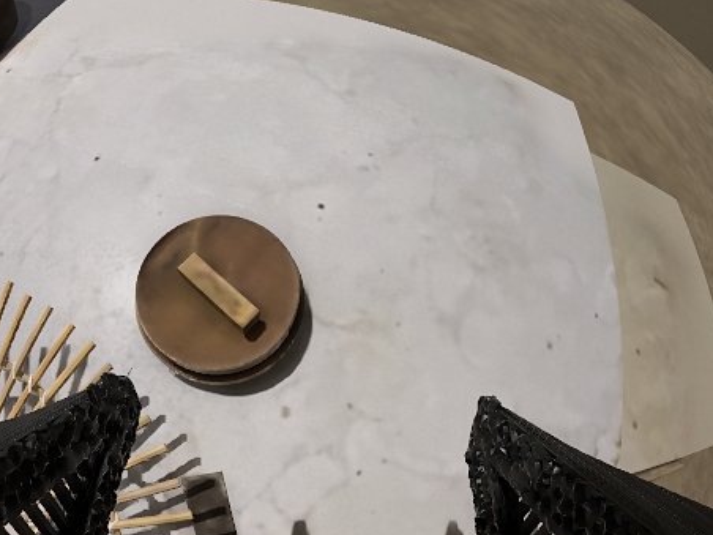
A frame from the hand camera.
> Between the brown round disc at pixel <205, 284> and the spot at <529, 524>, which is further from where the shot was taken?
The brown round disc at pixel <205, 284> is further.
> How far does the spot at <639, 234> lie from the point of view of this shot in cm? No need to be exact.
Roughly 67 centimeters from the viewpoint.
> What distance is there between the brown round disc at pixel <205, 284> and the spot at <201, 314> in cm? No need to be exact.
Somewhere around 2 centimeters.
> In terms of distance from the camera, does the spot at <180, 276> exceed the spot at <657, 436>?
Nope.
